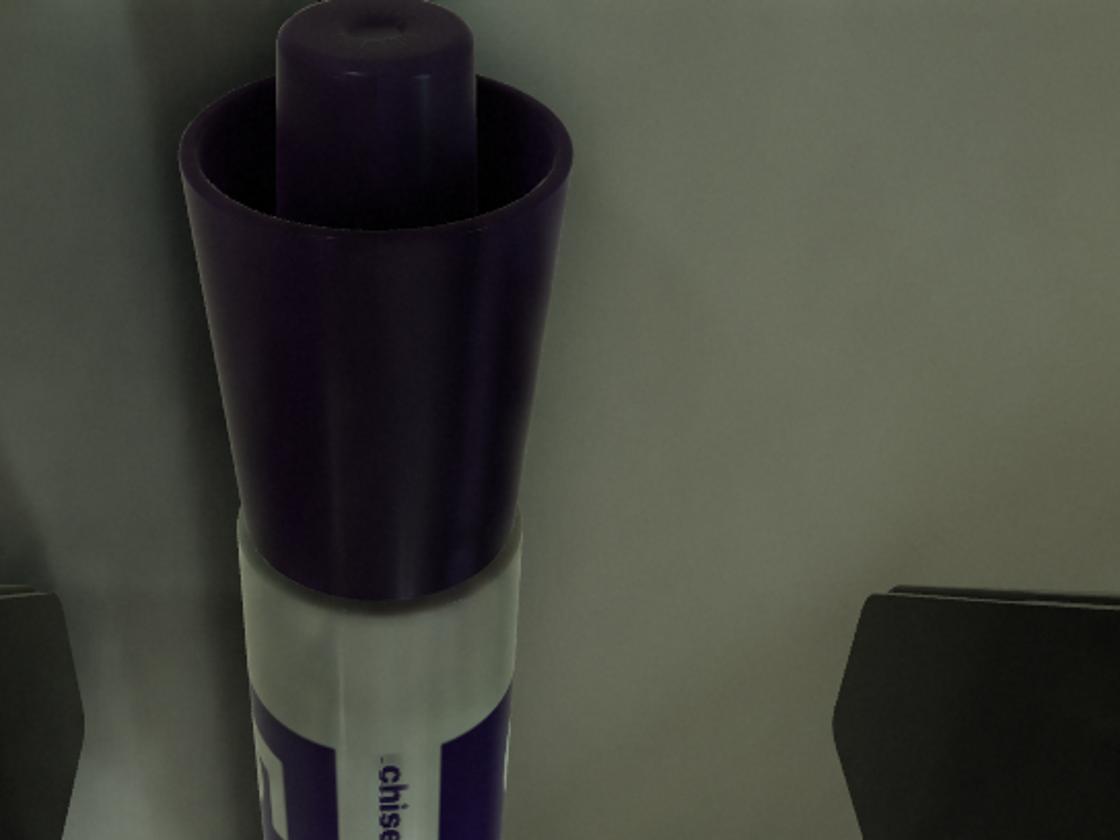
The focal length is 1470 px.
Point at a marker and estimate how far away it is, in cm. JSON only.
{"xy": [383, 701], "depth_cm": 8.1}
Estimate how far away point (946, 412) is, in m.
0.13
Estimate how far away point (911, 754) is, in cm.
7.6
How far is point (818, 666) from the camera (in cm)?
14.1
